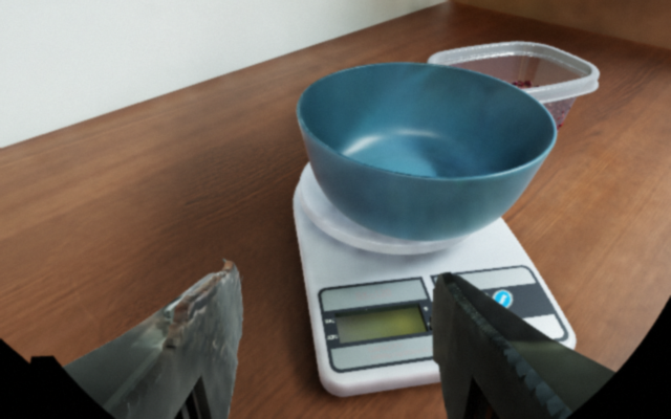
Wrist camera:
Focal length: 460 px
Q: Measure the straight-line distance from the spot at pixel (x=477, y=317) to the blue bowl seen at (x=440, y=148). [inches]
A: The 3D distance between the spot at pixel (x=477, y=317) and the blue bowl seen at (x=440, y=148) comes to 12.5 in.
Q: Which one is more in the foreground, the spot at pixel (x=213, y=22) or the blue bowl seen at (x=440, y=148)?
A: Of the spot at pixel (x=213, y=22) and the blue bowl seen at (x=440, y=148), the shallower in depth is the blue bowl seen at (x=440, y=148).
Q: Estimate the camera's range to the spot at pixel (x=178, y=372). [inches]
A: Seen from the camera, the spot at pixel (x=178, y=372) lies at a depth of 2.7 in.
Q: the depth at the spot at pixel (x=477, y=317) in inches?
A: Measured from the camera, the spot at pixel (x=477, y=317) is 3.1 in away.
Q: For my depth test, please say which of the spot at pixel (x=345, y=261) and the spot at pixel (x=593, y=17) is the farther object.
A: Comparing the spot at pixel (x=345, y=261) with the spot at pixel (x=593, y=17), the object at greater depth is the spot at pixel (x=593, y=17).
